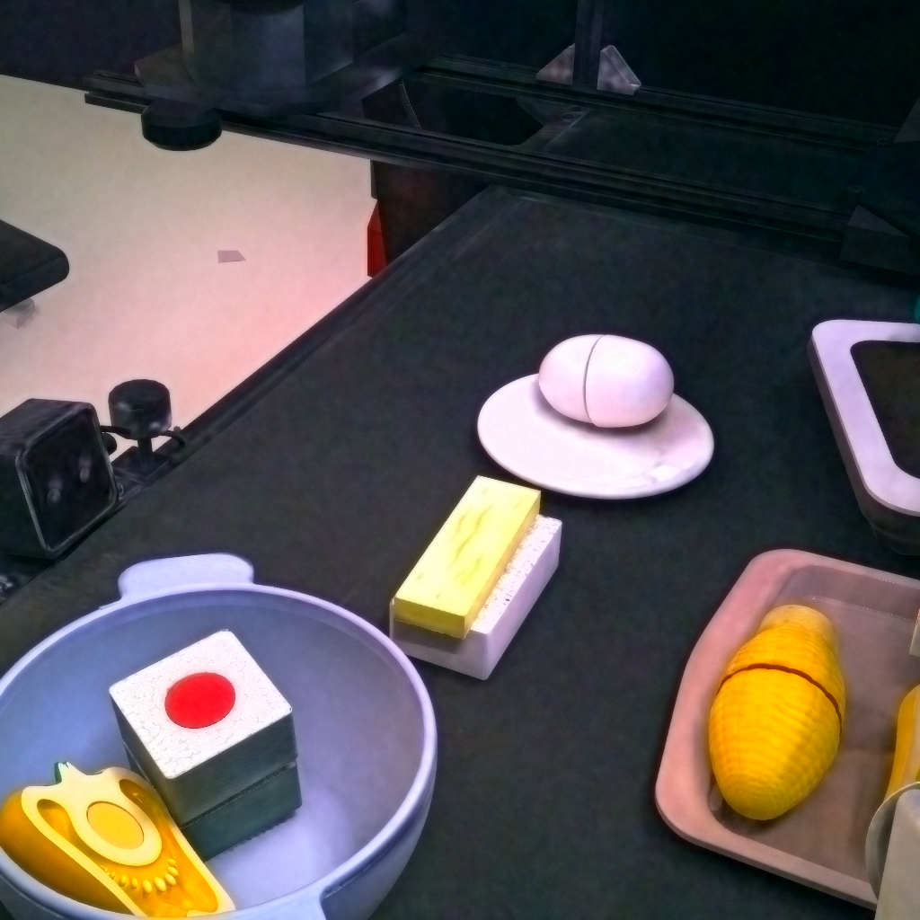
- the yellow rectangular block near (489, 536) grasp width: 2.6 centimetres.
